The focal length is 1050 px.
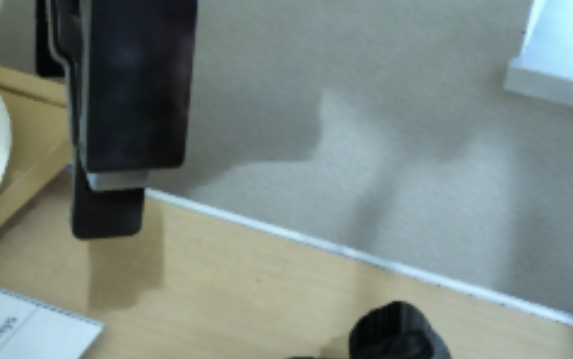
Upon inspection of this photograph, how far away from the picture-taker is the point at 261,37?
2.219 feet

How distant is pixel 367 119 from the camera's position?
0.68 m

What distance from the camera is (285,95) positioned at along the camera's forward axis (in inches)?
27.23

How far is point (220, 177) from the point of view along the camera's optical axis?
745 millimetres

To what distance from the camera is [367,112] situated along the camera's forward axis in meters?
0.68

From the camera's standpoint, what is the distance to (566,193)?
2.143 feet

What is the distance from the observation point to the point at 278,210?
0.74 metres

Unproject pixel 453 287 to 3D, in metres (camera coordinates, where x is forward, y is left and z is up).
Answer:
(0.567, -0.090, -0.058)

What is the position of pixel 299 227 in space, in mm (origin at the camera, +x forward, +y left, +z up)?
(742, -9, -34)

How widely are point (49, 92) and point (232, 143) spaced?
0.15 meters

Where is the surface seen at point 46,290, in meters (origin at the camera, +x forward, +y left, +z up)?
(0.535, 0.120, -0.055)

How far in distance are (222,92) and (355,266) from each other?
18.8cm

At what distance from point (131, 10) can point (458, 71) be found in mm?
405

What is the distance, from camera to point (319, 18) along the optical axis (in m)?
0.65

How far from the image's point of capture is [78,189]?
12.54 inches
